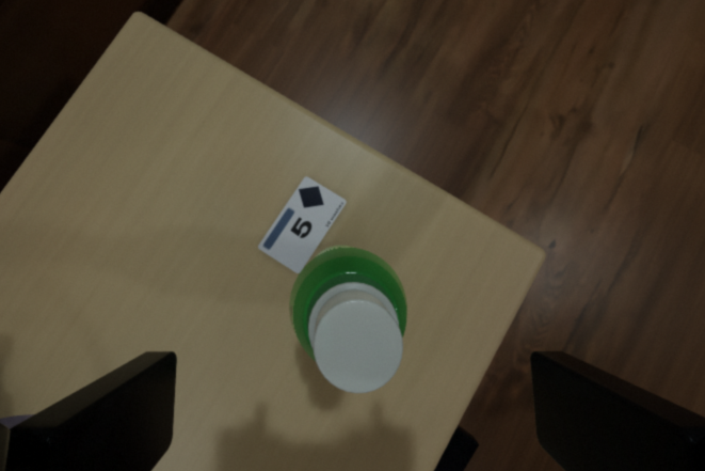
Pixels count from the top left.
width of the small white card in scene (m): 0.049
the small white card length estimate (m): 0.086
